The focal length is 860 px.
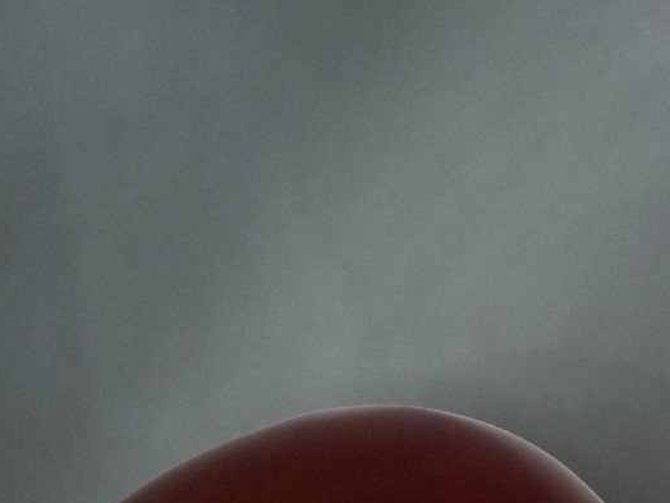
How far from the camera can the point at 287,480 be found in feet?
0.217

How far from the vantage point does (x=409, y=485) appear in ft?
0.209

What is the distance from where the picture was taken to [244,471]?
0.225 ft

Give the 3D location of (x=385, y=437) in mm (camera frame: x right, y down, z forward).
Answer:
(4, 15, 70)

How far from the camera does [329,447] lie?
7.0 centimetres

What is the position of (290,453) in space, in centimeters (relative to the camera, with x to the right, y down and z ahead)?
(-0.3, 1.6, 7.0)

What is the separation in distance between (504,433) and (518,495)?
0.037 ft

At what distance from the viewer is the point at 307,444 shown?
0.071 meters

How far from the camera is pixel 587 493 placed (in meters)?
0.069

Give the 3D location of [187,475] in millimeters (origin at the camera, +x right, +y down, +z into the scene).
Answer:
(-12, 18, 71)

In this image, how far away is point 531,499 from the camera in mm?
63

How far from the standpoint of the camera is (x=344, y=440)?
70mm

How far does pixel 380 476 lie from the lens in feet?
0.213
